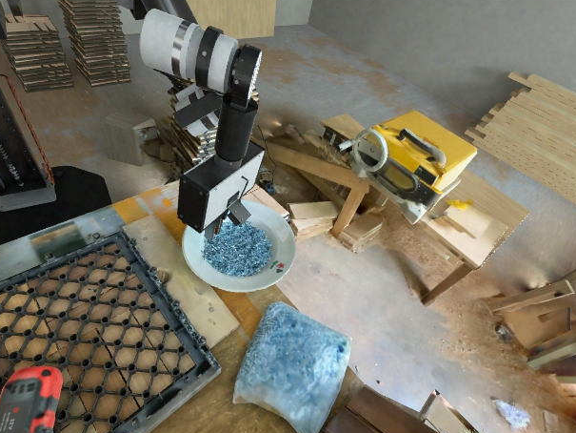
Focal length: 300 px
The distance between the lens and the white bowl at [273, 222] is 63 centimeters.
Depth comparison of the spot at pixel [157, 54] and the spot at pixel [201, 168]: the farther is the spot at pixel [201, 168].
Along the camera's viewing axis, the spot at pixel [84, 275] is 48 centimeters out.
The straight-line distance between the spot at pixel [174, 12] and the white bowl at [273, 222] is 47 centimeters.
